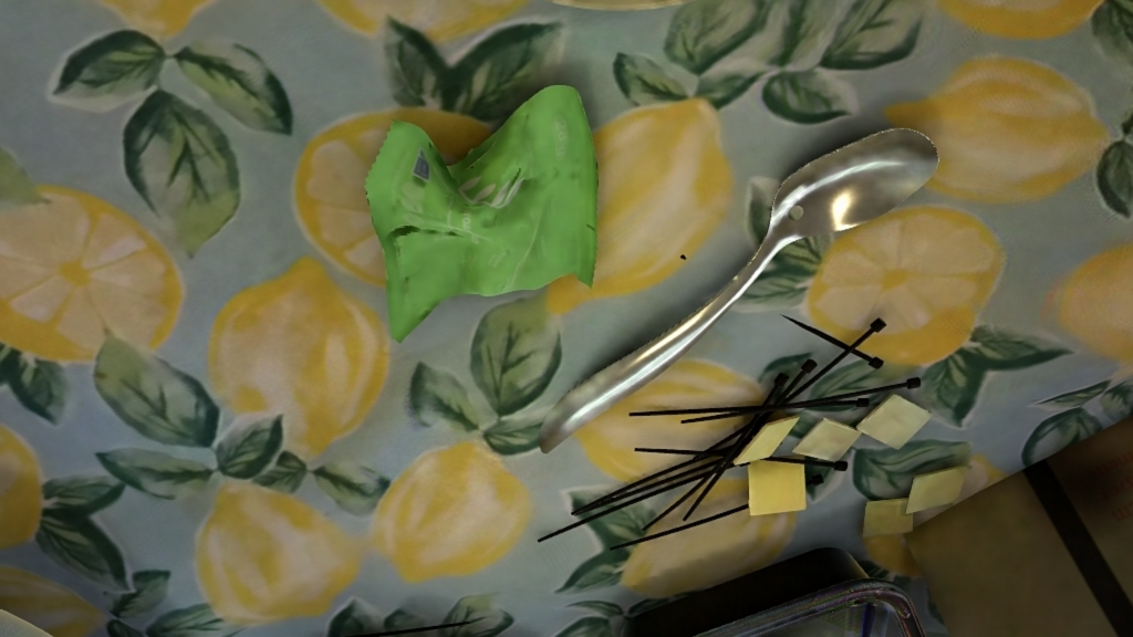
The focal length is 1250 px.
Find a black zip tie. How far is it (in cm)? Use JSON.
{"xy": [879, 324], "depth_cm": 48.7}
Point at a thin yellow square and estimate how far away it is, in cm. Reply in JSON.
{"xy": [782, 480], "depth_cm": 53.6}
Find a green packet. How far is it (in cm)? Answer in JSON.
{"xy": [426, 209], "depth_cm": 38.7}
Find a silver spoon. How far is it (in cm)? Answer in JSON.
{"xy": [873, 183], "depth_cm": 44.1}
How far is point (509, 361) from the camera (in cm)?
48.0
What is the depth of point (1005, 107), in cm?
43.6
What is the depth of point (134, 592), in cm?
52.2
